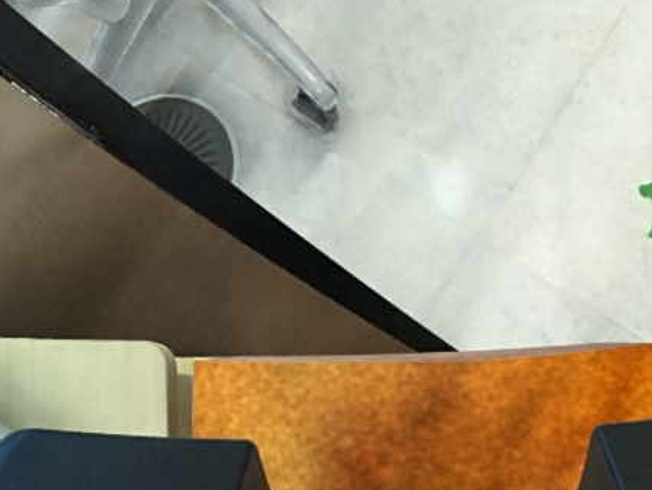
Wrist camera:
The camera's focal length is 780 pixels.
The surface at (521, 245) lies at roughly 40.4 inches from the camera.
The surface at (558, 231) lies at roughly 40.3 inches from the camera.
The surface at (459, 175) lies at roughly 41.6 inches from the camera.
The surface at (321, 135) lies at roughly 43.2 inches from the camera.
